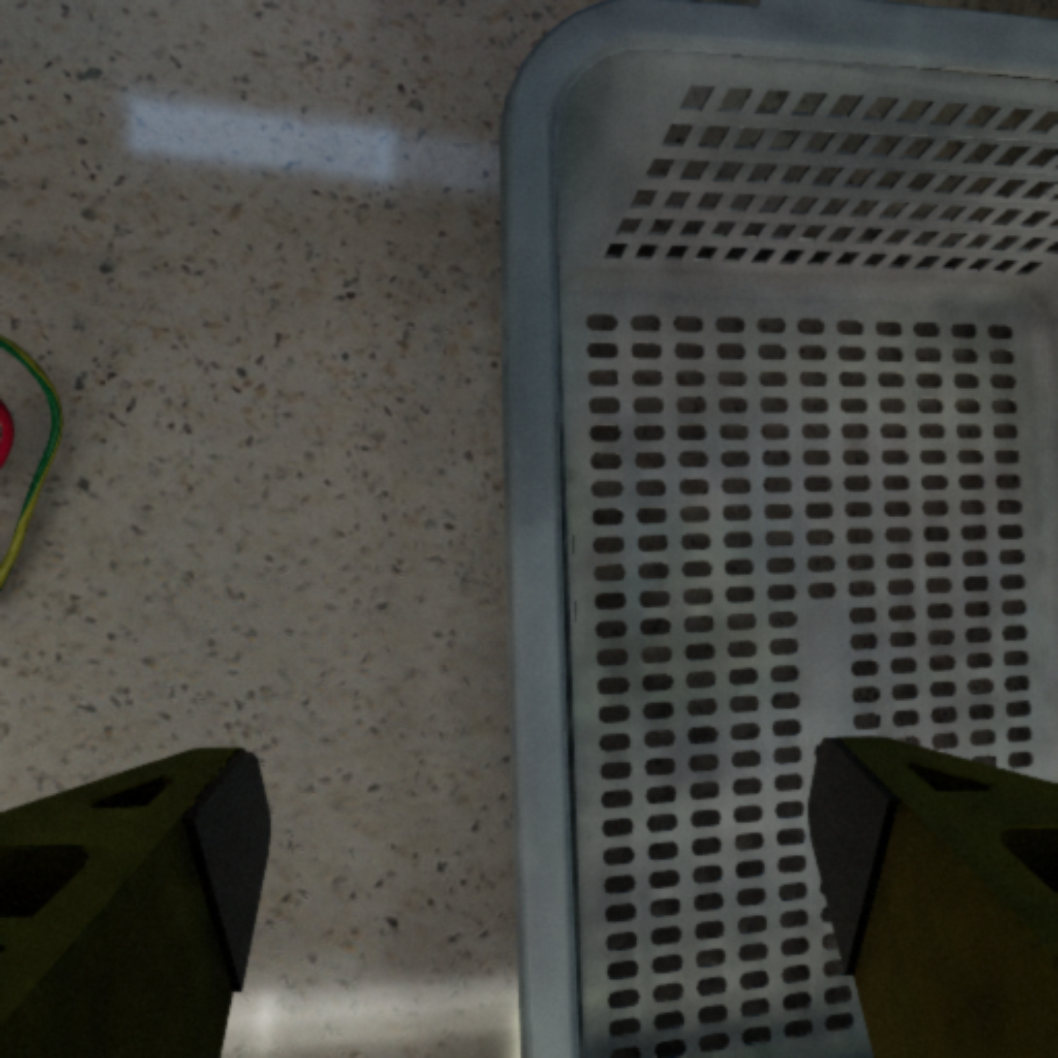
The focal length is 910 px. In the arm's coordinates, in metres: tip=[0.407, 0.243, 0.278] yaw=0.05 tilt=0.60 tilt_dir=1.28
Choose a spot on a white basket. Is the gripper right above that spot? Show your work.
White basket: pixel (598, 67)
Spot straight below the gripper: (394, 632)
Error right in the picture ≈ 0.042 m
Error up in the picture ≈ 0.138 m
Picture right, in the arm's axes = (cos(yaw), sin(yaw)) = (cos(0.05), sin(0.05)) = (0.999, 0.050)
Picture up, in the arm's axes = (-sin(yaw), cos(yaw)) = (-0.050, 0.999)
Move = error right × picture right + error up × picture up = 0.042 × (0.999, 0.050) + 0.138 × (-0.050, 0.999) = (0.035, 0.140) m
New position = tip + move = (0.407, 0.243) + (0.035, 0.140) = (0.442, 0.383) m
Length of the move = √(0.035² + 0.140²) = 0.144 m
Lined up (within 0.02 m)? 0.144 ≥ 0.02, so no
